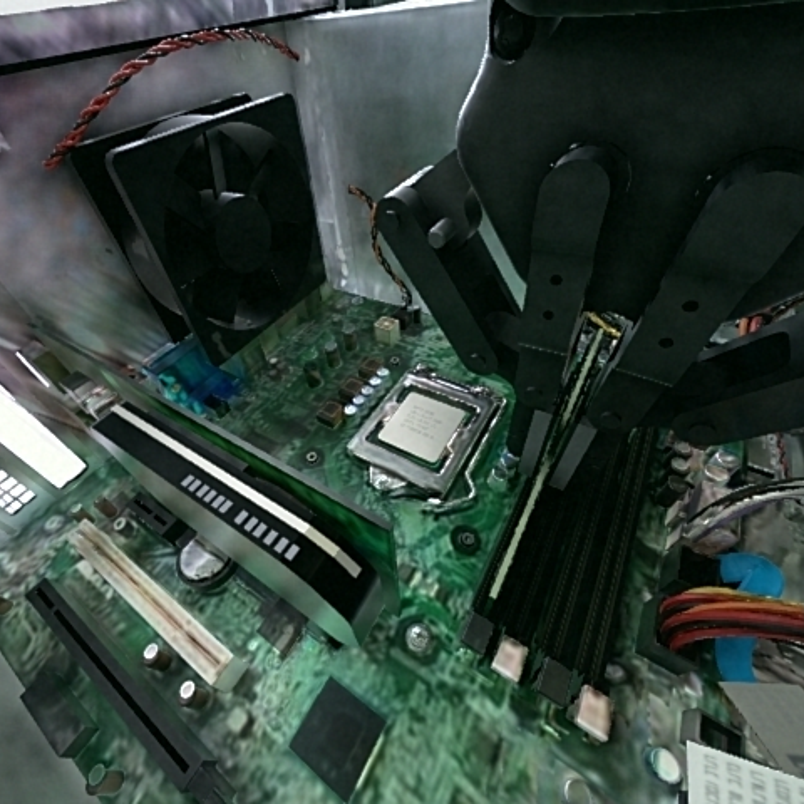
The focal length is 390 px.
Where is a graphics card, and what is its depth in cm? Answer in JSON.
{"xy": [260, 505], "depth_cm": 8.6}
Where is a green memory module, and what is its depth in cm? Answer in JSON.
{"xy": [570, 406], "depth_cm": 14.9}
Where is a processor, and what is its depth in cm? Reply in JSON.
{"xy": [414, 419], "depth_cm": 18.0}
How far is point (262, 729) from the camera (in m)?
0.115
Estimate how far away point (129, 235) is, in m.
0.157
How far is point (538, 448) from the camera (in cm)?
13.1
